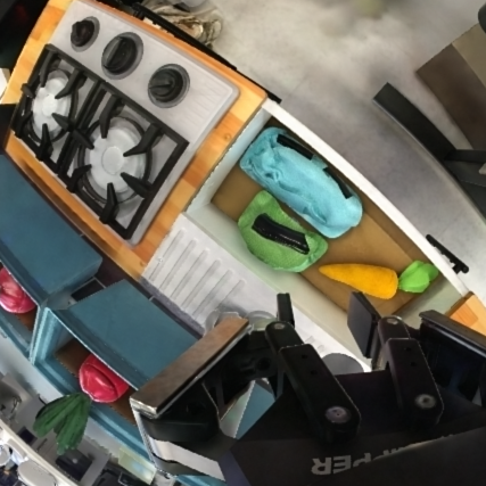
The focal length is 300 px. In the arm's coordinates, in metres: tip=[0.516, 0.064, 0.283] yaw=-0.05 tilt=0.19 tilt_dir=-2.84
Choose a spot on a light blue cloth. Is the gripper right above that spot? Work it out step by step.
Light blue cloth: at (285, 169)
Where the gripper would land: (319, 221)
Offset right in the image ~ -0.043 m
Offset up in the image ~ 0.066 m
Image right, in the arm's axes = (cos(yaw), sin(yaw)) = (cos(-0.05), sin(-0.05)) = (0.999, -0.050)
Image up, in the arm's axes = (-sin(yaw), cos(yaw)) = (0.050, 0.999)
Move = offset right * image right + offset up * image up = -0.043 * (0.999, -0.050) + 0.066 * (0.050, 0.999) = (-0.040, 0.068) m
Target = tip + move = (0.516, 0.064) + (-0.040, 0.068) = (0.476, 0.132) m
Length of the move = sqrt((-0.040)**2 + 0.068**2) = 0.079 m
Lined up (within 0.02 m)? 0.079 >= 0.02, so no
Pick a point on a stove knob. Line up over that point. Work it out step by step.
Stove knob: at (117, 49)
Where the gripper would land: (319, 221)
Offset right in the image ~ -0.213 m
Offset up in the image ~ 0.216 m
Image right, in the arm's axes = (cos(yaw), sin(yaw)) = (cos(-0.05), sin(-0.05)) = (0.999, -0.050)
Image up, in the arm's axes = (-sin(yaw), cos(yaw)) = (0.050, 0.999)
Move = offset right * image right + offset up * image up = -0.213 * (0.999, -0.050) + 0.216 * (0.050, 0.999) = (-0.202, 0.226) m
Target = tip + move = (0.516, 0.064) + (-0.202, 0.226) = (0.314, 0.290) m
Length of the move = sqrt((-0.202)**2 + 0.226**2) = 0.303 m
Already lined up (within 0.02 m)? 0.303 >= 0.02, so no
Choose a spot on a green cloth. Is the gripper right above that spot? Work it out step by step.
Green cloth: at (269, 241)
Where the gripper would land: (319, 221)
Offset right in the image ~ -0.059 m
Offset up in the image ~ -0.020 m
Image right, in the arm's axes = (cos(yaw), sin(yaw)) = (cos(-0.05), sin(-0.05)) = (0.999, -0.050)
Image up, in the arm's axes = (-sin(yaw), cos(yaw)) = (0.050, 0.999)
Move = offset right * image right + offset up * image up = -0.059 * (0.999, -0.050) + (-0.020) * (0.050, 0.999) = (-0.060, -0.017) m
Target = tip + move = (0.516, 0.064) + (-0.060, -0.017) = (0.456, 0.047) m
Length of the move = sqrt((-0.060)**2 + (-0.017)**2) = 0.062 m
Lined up (within 0.02 m)? 0.062 >= 0.02, so no
